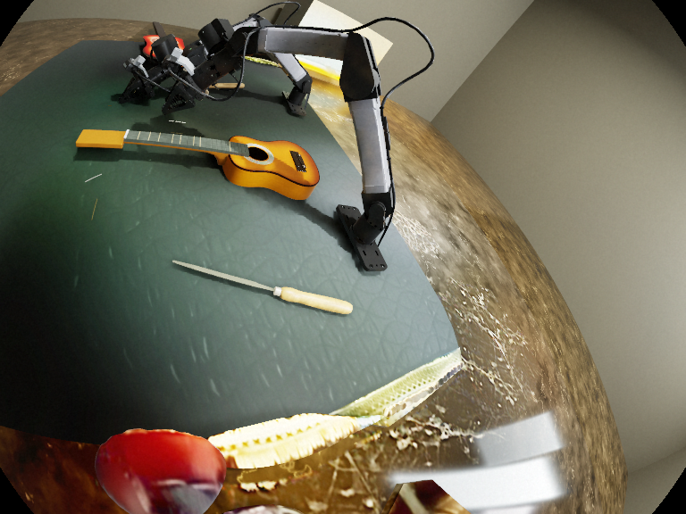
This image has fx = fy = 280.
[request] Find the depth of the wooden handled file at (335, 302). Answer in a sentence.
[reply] The wooden handled file at (335, 302) appears at a camera distance of 50.7 cm.
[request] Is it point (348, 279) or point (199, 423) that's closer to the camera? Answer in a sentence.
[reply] Of point (199, 423) and point (348, 279), the one nearer the lens is point (199, 423).
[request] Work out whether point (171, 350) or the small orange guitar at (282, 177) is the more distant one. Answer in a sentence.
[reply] When point (171, 350) and the small orange guitar at (282, 177) are compared by camera distance, the farther is the small orange guitar at (282, 177).
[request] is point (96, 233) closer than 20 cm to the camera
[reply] No.
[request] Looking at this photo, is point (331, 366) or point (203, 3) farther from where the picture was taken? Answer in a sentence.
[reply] Looking at point (331, 366) and point (203, 3), the one further back is point (203, 3).
